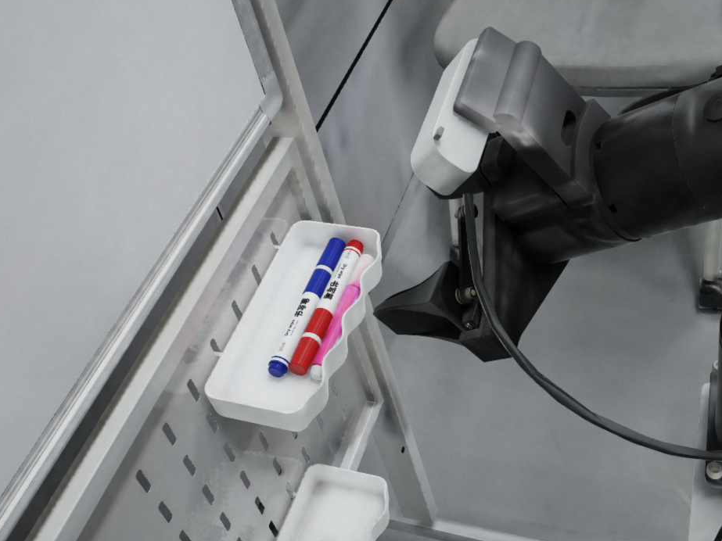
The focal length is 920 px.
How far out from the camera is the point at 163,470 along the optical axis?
0.665m

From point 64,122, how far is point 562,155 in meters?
0.291

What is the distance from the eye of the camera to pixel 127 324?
1.953ft

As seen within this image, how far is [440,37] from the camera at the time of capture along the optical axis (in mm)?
1418

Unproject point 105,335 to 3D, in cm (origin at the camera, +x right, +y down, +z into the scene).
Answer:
(-16.1, 4.1, 57.9)

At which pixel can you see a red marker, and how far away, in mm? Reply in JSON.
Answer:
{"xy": [303, 357], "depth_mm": 719}

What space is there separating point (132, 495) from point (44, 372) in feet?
0.467

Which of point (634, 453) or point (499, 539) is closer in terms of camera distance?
point (499, 539)

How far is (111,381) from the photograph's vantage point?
39.78 inches

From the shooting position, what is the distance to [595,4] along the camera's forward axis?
137.2cm

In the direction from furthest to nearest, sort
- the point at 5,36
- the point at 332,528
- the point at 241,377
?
the point at 332,528
the point at 241,377
the point at 5,36

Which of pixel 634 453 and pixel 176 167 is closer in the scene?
pixel 176 167

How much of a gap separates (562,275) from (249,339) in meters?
0.978

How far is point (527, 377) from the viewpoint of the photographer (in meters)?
1.481

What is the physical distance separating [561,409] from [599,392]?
6.7 cm

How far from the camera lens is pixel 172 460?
674 mm

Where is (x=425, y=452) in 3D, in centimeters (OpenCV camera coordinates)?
(10.1, 28.3, 142.4)

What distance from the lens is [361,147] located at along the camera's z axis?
5.254 feet
